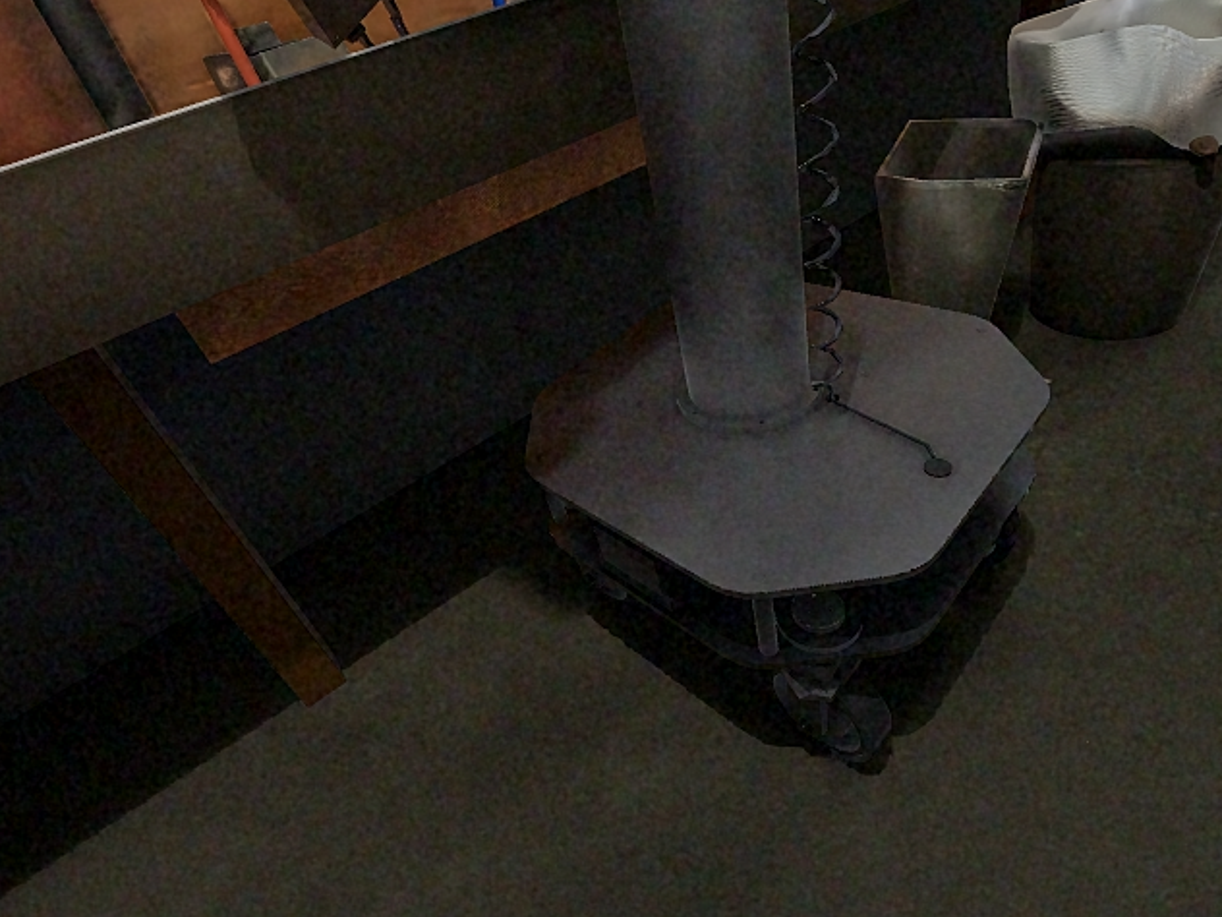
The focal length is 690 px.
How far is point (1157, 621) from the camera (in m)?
0.932
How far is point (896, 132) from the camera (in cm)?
206.7
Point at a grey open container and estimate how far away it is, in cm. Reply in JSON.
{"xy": [940, 190], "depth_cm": 114.9}
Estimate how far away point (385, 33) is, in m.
1.165
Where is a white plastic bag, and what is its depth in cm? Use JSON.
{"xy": [1108, 78], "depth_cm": 113.7}
